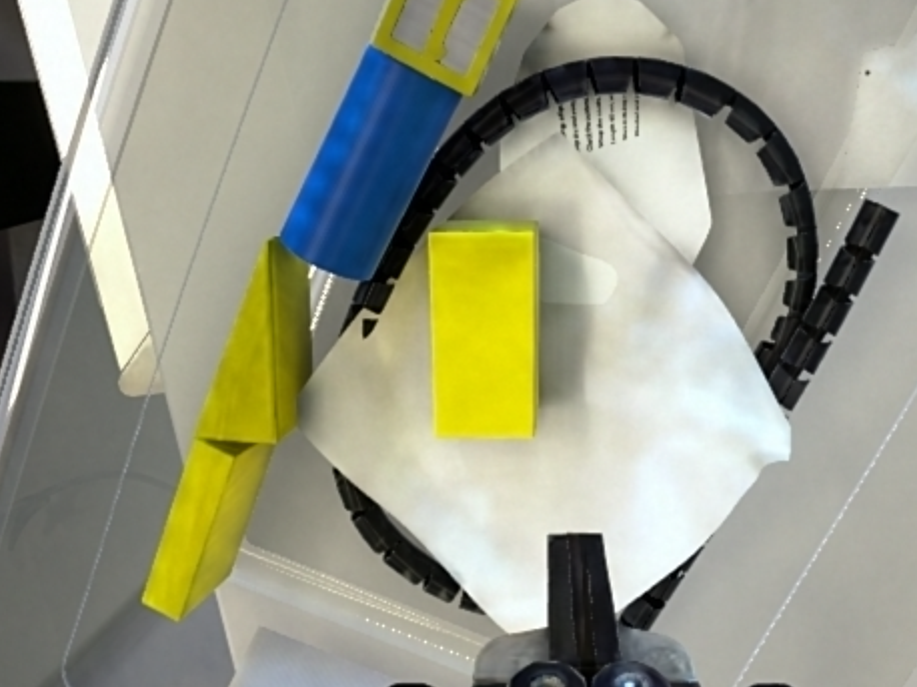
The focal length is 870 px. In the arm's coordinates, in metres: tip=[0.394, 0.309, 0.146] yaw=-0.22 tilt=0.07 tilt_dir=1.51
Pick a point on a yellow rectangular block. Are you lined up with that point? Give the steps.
Yellow rectangular block: pixel (209, 559)
Spot straight below the gripper: (559, 387)
Offset right in the picture ~ -0.109 m
Offset up in the picture ~ -0.050 m
Picture right, in the arm's axes = (cos(yaw), sin(yaw)) = (cos(-0.22), sin(-0.22)) = (0.976, -0.218)
Picture up, in the arm's axes = (-sin(yaw), cos(yaw)) = (0.218, 0.976)
Move = offset right * picture right + offset up * picture up = -0.109 * (0.976, -0.218) + (-0.050) * (0.218, 0.976) = (-0.117, -0.025) m
Goal = tip + move = (0.394, 0.309) + (-0.117, -0.025) = (0.277, 0.284) m
Length of the move = sqrt((-0.117)**2 + (-0.025)**2) = 0.120 m
Lined up (within 0.02 m)? 0.120 >= 0.02, so no
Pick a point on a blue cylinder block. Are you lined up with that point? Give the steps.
Blue cylinder block: pixel (357, 193)
Spot straight below the gripper: (559, 387)
Offset right in the picture ~ -0.056 m
Offset up in the picture ~ 0.065 m
Picture right, in the arm's axes = (cos(yaw), sin(yaw)) = (cos(-0.22), sin(-0.22)) = (0.976, -0.218)
Picture up, in the arm's axes = (-sin(yaw), cos(yaw)) = (0.218, 0.976)
Move = offset right * picture right + offset up * picture up = -0.056 * (0.976, -0.218) + 0.065 * (0.218, 0.976) = (-0.040, 0.076) m
Goal = tip + move = (0.394, 0.309) + (-0.040, 0.076) = (0.354, 0.385) m
Length of the move = sqrt((-0.040)**2 + 0.076**2) = 0.086 m
Lined up (within 0.02 m)? 0.086 >= 0.02, so no
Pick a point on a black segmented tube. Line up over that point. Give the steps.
Black segmented tube: pixel (411, 229)
Spot straight below the gripper: (559, 387)
Offset right in the picture ~ -0.044 m
Offset up in the picture ~ 0.052 m
Picture right, in the arm's axes = (cos(yaw), sin(yaw)) = (cos(-0.22), sin(-0.22)) = (0.976, -0.218)
Picture up, in the arm's axes = (-sin(yaw), cos(yaw)) = (0.218, 0.976)
Move = offset right * picture right + offset up * picture up = -0.044 * (0.976, -0.218) + 0.052 * (0.218, 0.976) = (-0.032, 0.060) m
Goal = tip + move = (0.394, 0.309) + (-0.032, 0.060) = (0.362, 0.369) m
Length of the move = sqrt((-0.032)**2 + 0.060**2) = 0.068 m
Already lined up (within 0.02 m)? 0.068 >= 0.02, so no
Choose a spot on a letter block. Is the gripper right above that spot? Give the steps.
Letter block: pixel (427, 3)
Spot straight below the gripper: (559, 387)
Offset right in the picture ~ -0.036 m
Offset up in the picture ~ 0.114 m
Picture right, in the arm's axes = (cos(yaw), sin(yaw)) = (cos(-0.22), sin(-0.22)) = (0.976, -0.218)
Picture up, in the arm's axes = (-sin(yaw), cos(yaw)) = (0.218, 0.976)
Move = offset right * picture right + offset up * picture up = -0.036 * (0.976, -0.218) + 0.114 * (0.218, 0.976) = (-0.010, 0.119) m
Goal = tip + move = (0.394, 0.309) + (-0.010, 0.119) = (0.384, 0.428) m
Length of the move = sqrt((-0.010)**2 + 0.119**2) = 0.119 m
Lined up (within 0.02 m)? 0.119 >= 0.02, so no
